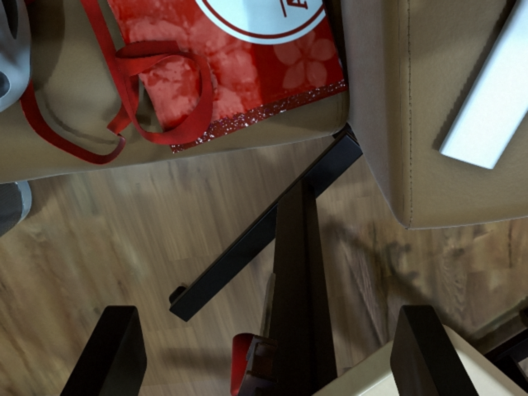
what correction lines the end effector up with the red bag at (x=199, y=49)? horizontal and vertical
Left 6.6 cm; up 2.7 cm
What's the sideways correction so the jaws line up with point (x=457, y=174)?
Right 11.5 cm
How do I get my jaws over to point (x=119, y=40)? Need all three directions.
Left 15.6 cm; up 3.1 cm; forward 38.2 cm
Would you need to slide right to line up with point (x=92, y=90)? Write 1 for yes and 0 for no.
0
If the end effector travels 80 cm straight along where it's pointed, does it stop short of the red bag at (x=199, y=49)? Write 1 for yes and 0 for no.
0
fingertips to point (x=92, y=90), forward component along the tool axis only?
37.9 cm
